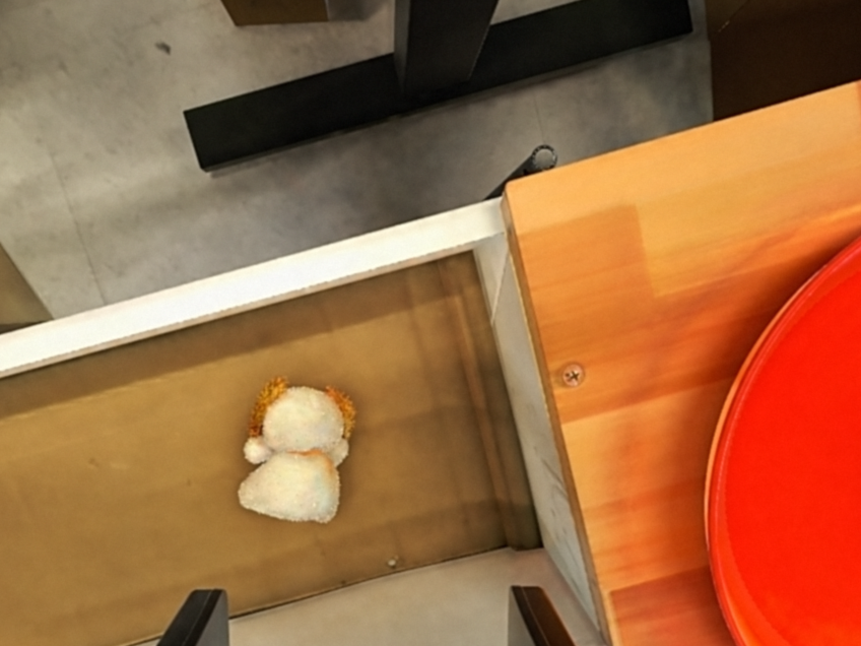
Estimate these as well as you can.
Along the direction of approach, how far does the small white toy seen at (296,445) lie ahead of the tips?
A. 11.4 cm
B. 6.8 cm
A. 11.4 cm
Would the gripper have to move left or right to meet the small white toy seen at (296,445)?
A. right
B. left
B. left
